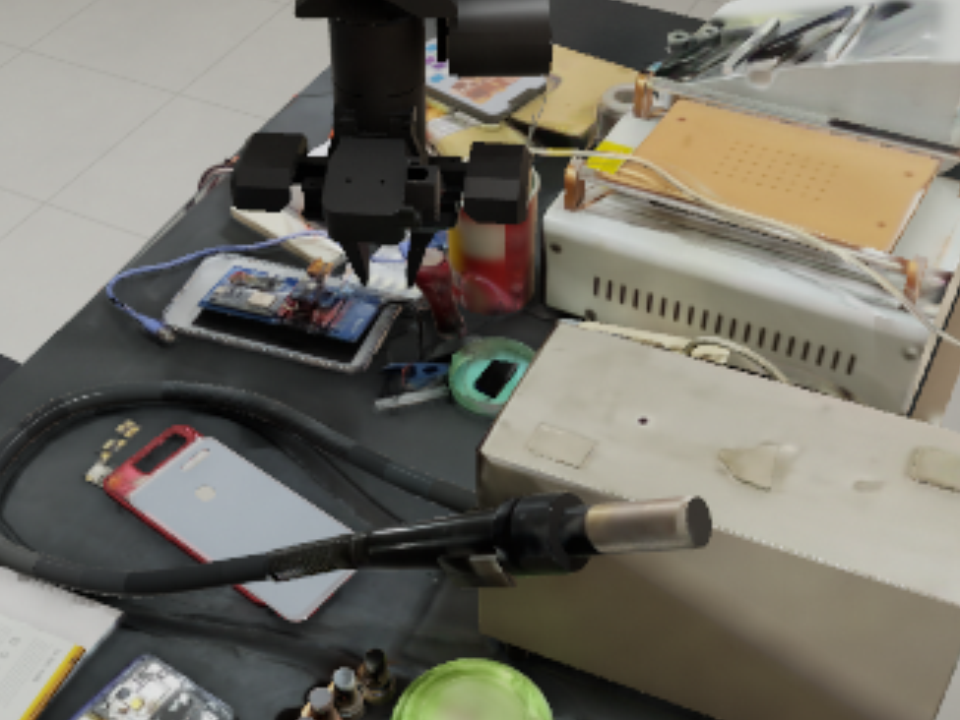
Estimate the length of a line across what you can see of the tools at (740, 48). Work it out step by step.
Actual size ≈ 16.4 cm
Endpoints: (664, 59), (858, 31)
Size in pixels = sqrt((858 - 664)^2 + (59 - 31)^2) = 196 px
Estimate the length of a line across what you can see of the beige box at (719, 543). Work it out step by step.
Actual size ≈ 19.0 cm
Endpoints: (675, 702), (766, 378)
Size in pixels = sqrt((766 - 675)^2 + (702 - 378)^2) = 337 px
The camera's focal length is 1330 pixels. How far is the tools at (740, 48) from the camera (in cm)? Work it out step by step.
Depth = focal length * actual size / size in pixels = 1330 * 16.4 / 196 = 111.3 cm
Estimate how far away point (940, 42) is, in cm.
108.5
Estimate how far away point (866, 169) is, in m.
0.945
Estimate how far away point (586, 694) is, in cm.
77.2
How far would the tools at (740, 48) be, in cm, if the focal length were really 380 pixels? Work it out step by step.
Depth = focal length * actual size / size in pixels = 380 * 16.4 / 196 = 31.8 cm
